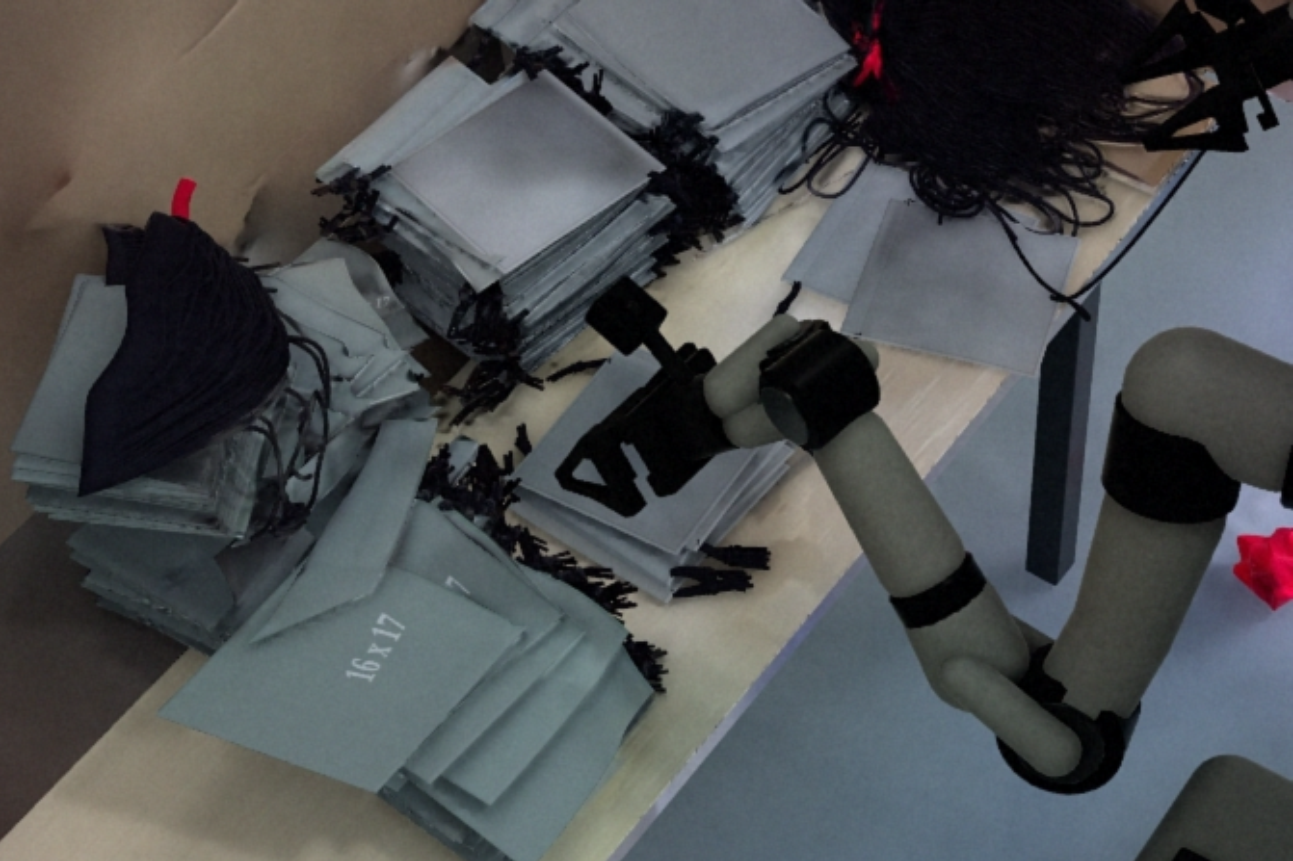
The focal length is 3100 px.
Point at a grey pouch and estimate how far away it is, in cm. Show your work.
Position in the image: (987, 291)
Opposite edges: (865, 264), (1059, 309)
Size in the image = √((1059 - 865)² + (309 - 264)²) = 199 px
Physical size ≈ 17.0 cm
Distance from the camera = focal length × physical size / size in the image = 3100 × 17.0 / 199 = 264.8 cm
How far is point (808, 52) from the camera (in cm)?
268.8
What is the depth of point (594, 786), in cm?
231.0
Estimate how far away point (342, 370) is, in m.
2.439
